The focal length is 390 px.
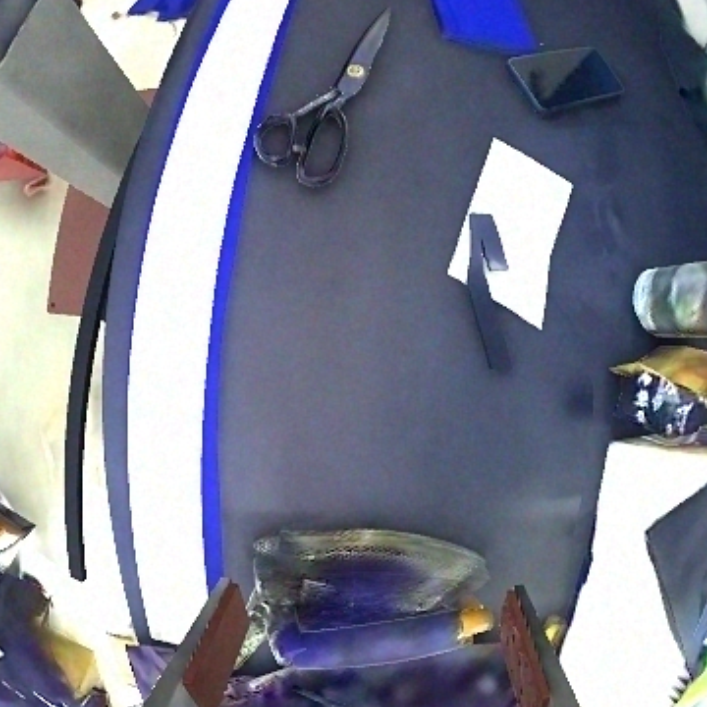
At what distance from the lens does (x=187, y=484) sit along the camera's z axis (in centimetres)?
33.0

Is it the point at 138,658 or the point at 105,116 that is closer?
the point at 138,658

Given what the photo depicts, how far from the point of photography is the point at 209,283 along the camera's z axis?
326 mm

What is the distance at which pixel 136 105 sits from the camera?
0.458m

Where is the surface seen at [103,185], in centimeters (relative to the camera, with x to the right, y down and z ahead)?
(-42.5, -27.1, 52.2)

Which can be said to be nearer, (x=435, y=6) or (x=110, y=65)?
(x=435, y=6)

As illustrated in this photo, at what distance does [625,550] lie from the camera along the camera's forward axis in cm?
30.3

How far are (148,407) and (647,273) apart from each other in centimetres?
52.3

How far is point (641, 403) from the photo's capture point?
0.303 meters

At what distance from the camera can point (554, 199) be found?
34.0 centimetres

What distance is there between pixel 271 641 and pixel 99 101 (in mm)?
629

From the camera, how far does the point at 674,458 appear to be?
257 millimetres

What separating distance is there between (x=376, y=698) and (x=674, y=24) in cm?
106.7

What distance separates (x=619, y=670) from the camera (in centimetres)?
26.0

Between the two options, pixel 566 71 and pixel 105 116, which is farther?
pixel 105 116

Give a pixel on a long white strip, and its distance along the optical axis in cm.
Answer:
[177,242], 32.1 cm

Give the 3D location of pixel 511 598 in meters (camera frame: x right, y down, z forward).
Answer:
(0.046, 0.075, 0.096)

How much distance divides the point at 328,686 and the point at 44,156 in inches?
29.10

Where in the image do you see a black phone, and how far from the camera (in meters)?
(539,87), 0.324 meters

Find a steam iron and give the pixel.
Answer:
[301,588]
